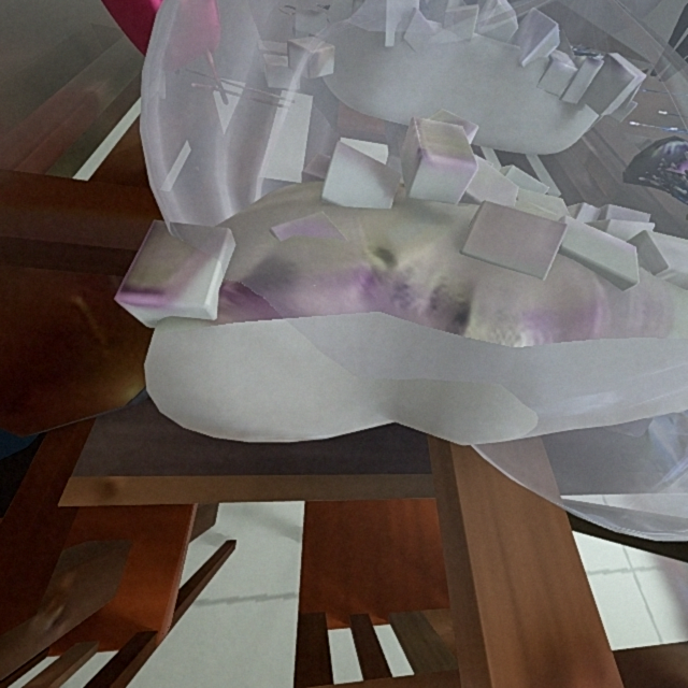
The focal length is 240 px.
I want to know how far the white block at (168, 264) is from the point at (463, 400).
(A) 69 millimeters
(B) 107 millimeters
B
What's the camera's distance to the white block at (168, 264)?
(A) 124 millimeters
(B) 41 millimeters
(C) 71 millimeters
C
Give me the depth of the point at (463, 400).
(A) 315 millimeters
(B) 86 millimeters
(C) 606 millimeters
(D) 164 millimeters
B
